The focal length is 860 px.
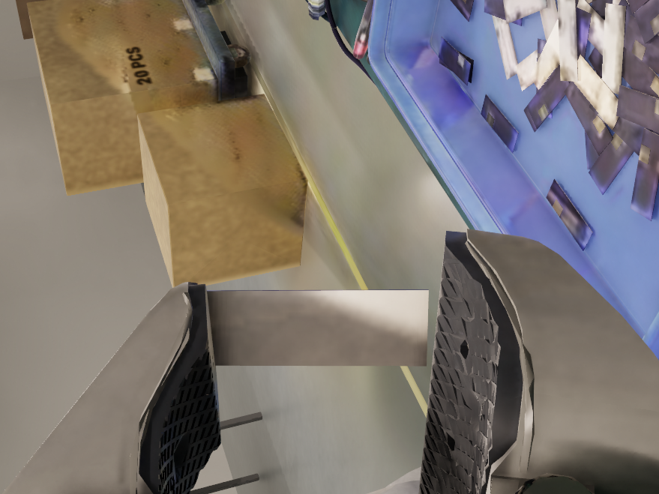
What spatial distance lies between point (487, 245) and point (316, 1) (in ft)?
1.931

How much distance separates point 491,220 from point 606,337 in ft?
1.046

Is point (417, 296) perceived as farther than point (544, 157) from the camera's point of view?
No

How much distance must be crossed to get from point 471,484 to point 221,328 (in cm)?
4.4

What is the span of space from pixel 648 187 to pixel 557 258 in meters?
0.256

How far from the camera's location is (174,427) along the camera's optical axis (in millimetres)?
107

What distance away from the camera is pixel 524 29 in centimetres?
39.7

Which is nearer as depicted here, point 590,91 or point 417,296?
point 417,296

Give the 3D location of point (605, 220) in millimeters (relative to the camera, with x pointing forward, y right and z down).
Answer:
(367, 115, -11)

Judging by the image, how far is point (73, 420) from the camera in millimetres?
102

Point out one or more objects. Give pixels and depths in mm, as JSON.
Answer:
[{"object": "dark purple rectangular tile", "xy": [585, 98], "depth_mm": 361}, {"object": "thin flat rectangle", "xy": [354, 342], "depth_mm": 129}]

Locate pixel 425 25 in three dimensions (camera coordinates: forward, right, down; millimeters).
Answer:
(478, 52, -122)

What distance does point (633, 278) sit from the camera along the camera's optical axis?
0.357 m

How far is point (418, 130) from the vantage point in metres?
0.443

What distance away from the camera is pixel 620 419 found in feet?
0.275

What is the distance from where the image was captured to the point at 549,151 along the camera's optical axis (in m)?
0.396

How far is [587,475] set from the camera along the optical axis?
0.282 ft

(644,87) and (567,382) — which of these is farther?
(644,87)
